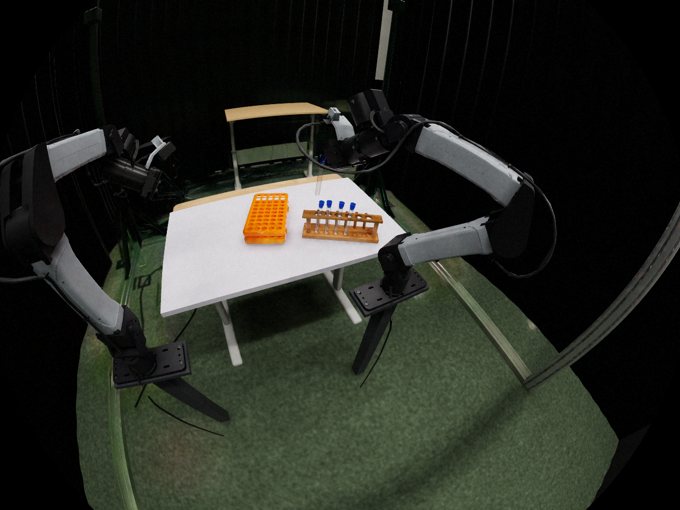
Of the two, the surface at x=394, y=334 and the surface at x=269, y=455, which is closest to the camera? the surface at x=269, y=455
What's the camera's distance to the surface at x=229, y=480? 22.4in
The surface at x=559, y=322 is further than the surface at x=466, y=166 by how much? 28.0in
